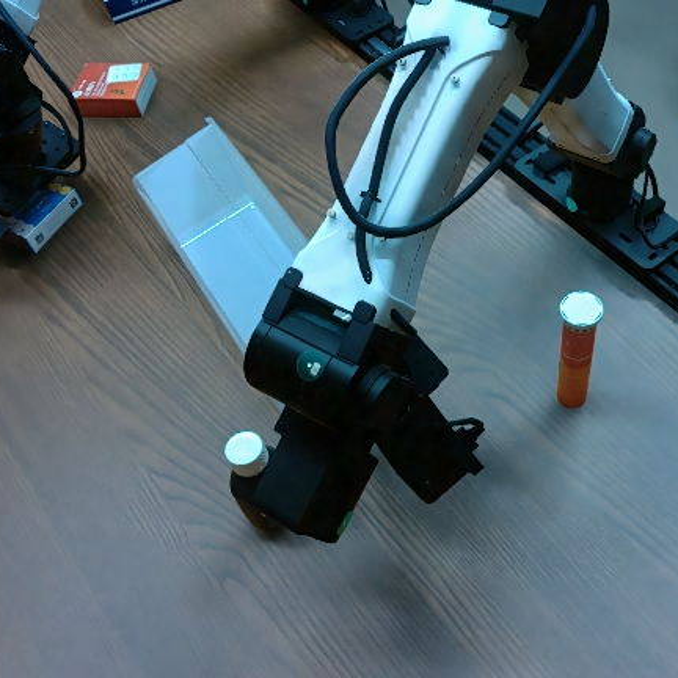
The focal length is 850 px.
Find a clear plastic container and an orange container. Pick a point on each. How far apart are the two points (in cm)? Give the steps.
Clear plastic container: at (242, 237), depth ≈ 76.3 cm
Orange container: at (573, 397), depth ≈ 76.4 cm
Gap in the image plane ≈ 32.9 cm
Depth gap = 76.4 - 76.3 = 0.1 cm
Distance = √(gap in the image plane² + depth gap²) = √(32.9² + 0.1²) = 32.9 cm
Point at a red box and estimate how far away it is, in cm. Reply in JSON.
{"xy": [134, 79], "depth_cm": 105.4}
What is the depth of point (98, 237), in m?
0.94
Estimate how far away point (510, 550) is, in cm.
70.8
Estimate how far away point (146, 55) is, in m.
1.13
